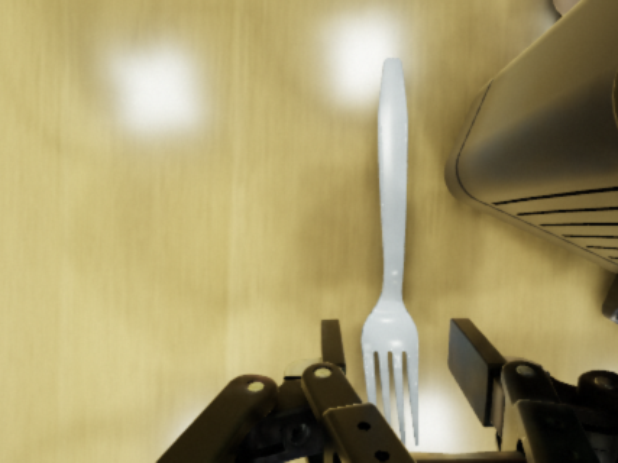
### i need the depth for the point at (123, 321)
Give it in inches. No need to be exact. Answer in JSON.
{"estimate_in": 8}

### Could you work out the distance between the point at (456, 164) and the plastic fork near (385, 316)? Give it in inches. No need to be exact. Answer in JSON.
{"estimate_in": 3}

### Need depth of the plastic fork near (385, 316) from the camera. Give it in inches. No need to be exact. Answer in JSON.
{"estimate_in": 7}

